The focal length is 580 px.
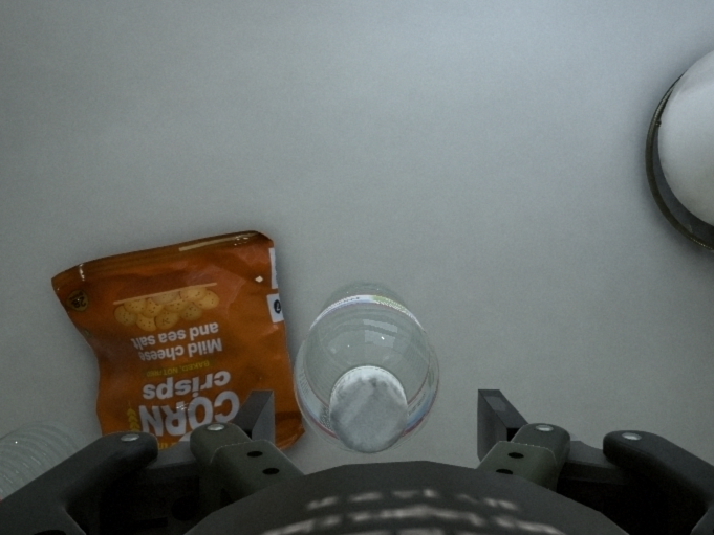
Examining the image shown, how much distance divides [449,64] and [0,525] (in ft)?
1.190

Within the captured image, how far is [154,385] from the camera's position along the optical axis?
36.5 centimetres

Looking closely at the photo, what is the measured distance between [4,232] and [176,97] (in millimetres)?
148

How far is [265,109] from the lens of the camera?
0.391 metres

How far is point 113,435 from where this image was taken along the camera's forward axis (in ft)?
0.444

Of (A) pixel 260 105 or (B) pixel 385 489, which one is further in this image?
(A) pixel 260 105

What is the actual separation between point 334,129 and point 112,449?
0.980 feet

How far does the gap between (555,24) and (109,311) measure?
344 millimetres

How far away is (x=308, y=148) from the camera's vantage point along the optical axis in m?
0.392

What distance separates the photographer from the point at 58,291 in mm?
366

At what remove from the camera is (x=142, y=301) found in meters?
0.368

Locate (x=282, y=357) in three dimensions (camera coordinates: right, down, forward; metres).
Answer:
(-0.049, 0.059, 0.382)

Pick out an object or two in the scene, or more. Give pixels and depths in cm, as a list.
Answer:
- paper towel holder [660,200]: 37.7 cm

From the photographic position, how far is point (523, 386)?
40.2cm

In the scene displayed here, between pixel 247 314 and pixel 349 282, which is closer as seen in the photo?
pixel 247 314

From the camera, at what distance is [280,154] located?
0.393 metres

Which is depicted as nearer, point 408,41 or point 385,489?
point 385,489

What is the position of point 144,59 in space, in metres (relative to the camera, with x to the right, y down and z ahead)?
(-0.141, -0.138, 0.390)
